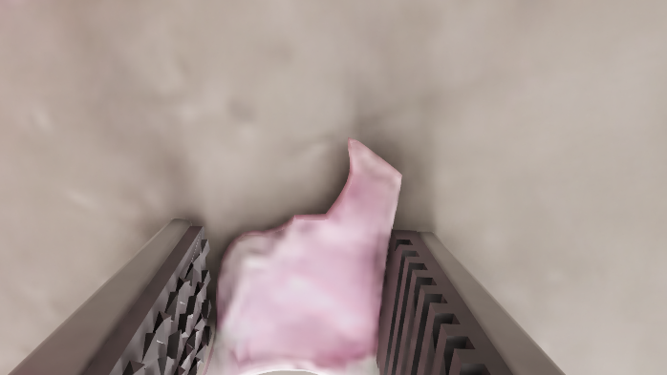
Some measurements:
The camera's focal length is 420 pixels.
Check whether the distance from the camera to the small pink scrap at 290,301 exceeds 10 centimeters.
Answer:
No.
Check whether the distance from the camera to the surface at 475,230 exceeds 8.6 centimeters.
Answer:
No.
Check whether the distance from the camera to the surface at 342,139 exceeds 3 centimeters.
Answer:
Yes.
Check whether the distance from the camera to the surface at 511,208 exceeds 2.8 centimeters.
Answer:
Yes.
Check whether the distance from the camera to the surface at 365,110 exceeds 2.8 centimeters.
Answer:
Yes.
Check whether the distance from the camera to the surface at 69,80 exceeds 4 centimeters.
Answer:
Yes.
